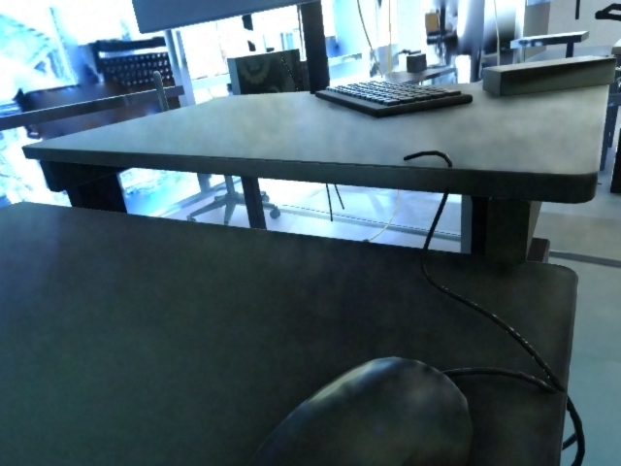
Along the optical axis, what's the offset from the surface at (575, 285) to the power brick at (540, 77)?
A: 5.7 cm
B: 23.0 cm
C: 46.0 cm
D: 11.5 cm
B: 23.0 cm
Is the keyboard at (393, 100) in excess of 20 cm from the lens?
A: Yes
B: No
A: Yes
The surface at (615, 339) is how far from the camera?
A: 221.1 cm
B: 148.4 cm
B: 148.4 cm
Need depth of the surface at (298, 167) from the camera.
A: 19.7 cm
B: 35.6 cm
B: 35.6 cm
